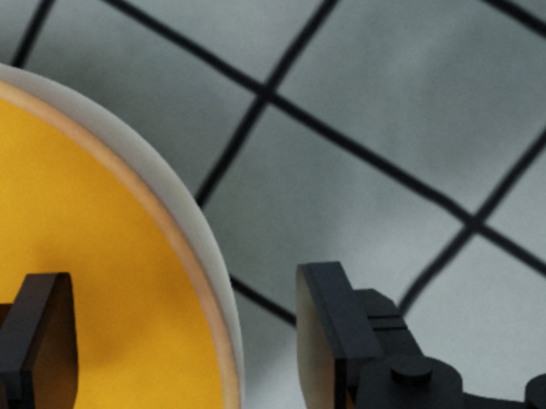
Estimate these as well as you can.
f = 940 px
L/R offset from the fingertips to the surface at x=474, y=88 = 5.6 cm to the right.
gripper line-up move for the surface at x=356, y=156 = 3.5 cm to the right, 1.8 cm up.
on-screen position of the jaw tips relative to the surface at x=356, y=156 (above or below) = Below.
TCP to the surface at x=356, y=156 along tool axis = 4.4 cm.
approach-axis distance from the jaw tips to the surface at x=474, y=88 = 3.9 cm.
